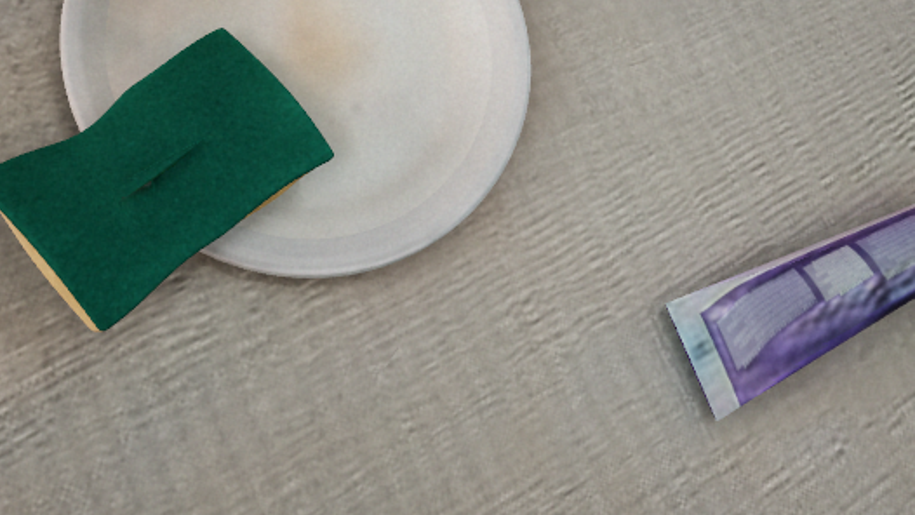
what depth is the yellow green sponge @ (94, 192) at
Answer in a sentence.
Answer:
It's 248 millimetres away.
Tell me the actual length of the yellow green sponge @ (94, 192). Tell me briefly.
Answer:
Maybe 98 millimetres.
What's the minimum gripper opening that fits around the yellow green sponge @ (94, 192)? Answer in a sentence.
Answer:
I'd say 56 millimetres.
